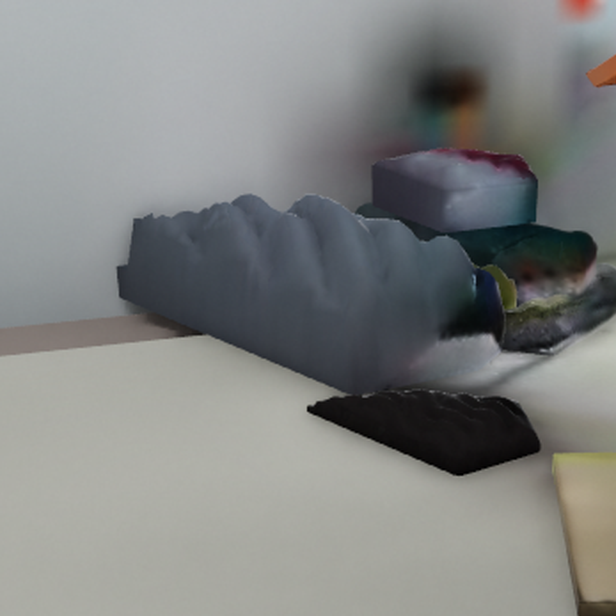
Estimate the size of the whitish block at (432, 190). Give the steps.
Physical span: about 15.0 cm
Edge pixels: (372, 190), (537, 190)
Apparent span = 537 - 372 = 165 px
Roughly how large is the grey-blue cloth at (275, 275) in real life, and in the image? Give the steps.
Physical span: about 34.7 cm
Edge pixels: (133, 229), (502, 348)
Apparent span = sqrt((502 - 133)^2 + (348 - 229)^2) = 388 px
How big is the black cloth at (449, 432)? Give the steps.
Physical span: about 17.3 cm
Edge pixels: (334, 423), (539, 440)
Apparent span = sqrt((539 - 334)^2 + (440 - 423)^2) = 206 px
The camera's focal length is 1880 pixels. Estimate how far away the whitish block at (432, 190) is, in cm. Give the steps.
Distance from the camera = focal length * physical span / apparent span = 1880 * 15.0 / 165 = 170.9 cm
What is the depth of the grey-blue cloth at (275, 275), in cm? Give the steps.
Distance from the camera = focal length * physical span / apparent span = 1880 * 34.7 / 388 = 168.1 cm
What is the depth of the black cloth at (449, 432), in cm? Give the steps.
Distance from the camera = focal length * physical span / apparent span = 1880 * 17.3 / 206 = 157.9 cm
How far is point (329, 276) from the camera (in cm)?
159.6
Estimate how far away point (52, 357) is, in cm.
164.4
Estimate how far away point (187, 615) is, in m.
1.36
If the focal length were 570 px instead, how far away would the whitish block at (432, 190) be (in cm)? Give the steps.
Distance from the camera = focal length * physical span / apparent span = 570 * 15.0 / 165 = 51.8 cm
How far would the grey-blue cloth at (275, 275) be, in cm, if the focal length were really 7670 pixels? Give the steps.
Distance from the camera = focal length * physical span / apparent span = 7670 * 34.7 / 388 = 686.0 cm
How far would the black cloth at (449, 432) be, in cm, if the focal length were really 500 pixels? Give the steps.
Distance from the camera = focal length * physical span / apparent span = 500 * 17.3 / 206 = 42.0 cm
